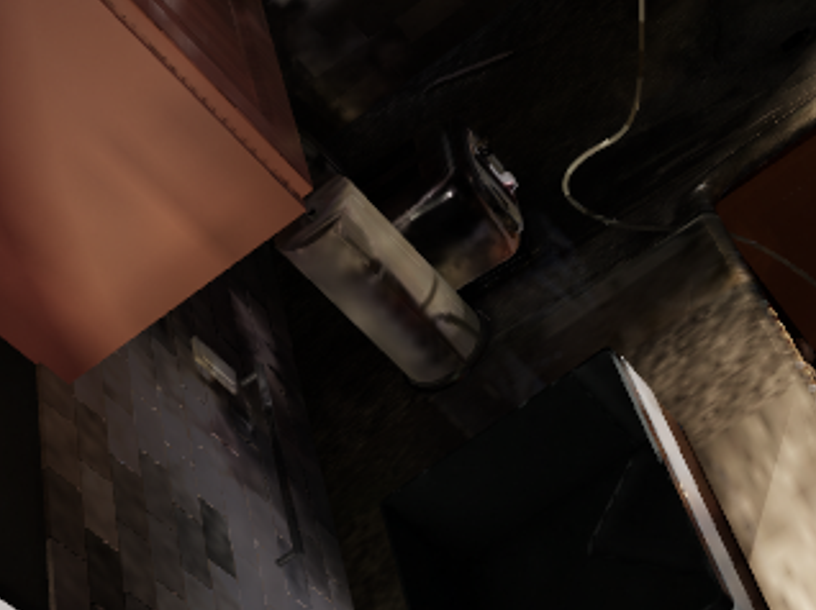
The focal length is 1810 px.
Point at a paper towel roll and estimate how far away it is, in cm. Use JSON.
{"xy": [432, 334], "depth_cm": 227.2}
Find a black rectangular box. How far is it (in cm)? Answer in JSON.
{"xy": [627, 567], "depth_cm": 195.8}
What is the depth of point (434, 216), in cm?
229.7
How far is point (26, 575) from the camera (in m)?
1.570
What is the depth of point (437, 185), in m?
2.282
